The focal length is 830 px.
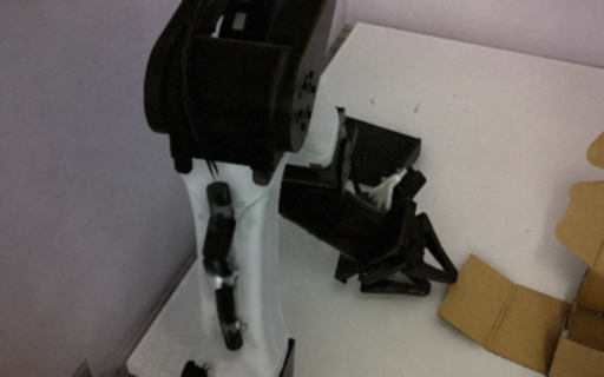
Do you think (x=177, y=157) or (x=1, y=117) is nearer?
(x=177, y=157)

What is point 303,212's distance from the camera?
788mm

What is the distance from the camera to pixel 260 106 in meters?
0.473

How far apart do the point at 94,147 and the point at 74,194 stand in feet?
0.146

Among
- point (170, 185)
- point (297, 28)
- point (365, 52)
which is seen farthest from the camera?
point (365, 52)

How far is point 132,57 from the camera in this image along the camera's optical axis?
2.424 ft

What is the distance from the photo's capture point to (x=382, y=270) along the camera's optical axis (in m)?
0.822

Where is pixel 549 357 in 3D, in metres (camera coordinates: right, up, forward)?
(0.248, -0.170, 0.828)

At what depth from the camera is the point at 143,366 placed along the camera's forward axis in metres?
0.833

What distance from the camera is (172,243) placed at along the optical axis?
91.0cm

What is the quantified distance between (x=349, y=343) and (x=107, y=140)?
1.050ft

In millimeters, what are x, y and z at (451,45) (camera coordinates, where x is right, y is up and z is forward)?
(226, 217, 1255)

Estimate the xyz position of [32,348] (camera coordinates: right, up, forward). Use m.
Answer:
(-0.233, -0.138, 0.714)

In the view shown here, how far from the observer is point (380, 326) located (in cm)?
86.4

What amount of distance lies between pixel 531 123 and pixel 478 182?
0.480ft

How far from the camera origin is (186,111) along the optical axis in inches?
18.66

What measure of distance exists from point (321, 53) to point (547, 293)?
1.592ft

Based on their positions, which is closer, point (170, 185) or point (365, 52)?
point (170, 185)

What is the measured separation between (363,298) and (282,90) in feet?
1.523

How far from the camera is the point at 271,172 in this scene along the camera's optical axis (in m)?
0.501

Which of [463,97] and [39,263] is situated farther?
[463,97]

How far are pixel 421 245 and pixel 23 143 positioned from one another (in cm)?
39.4

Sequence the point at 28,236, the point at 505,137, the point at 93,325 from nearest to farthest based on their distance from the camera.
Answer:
the point at 28,236
the point at 93,325
the point at 505,137
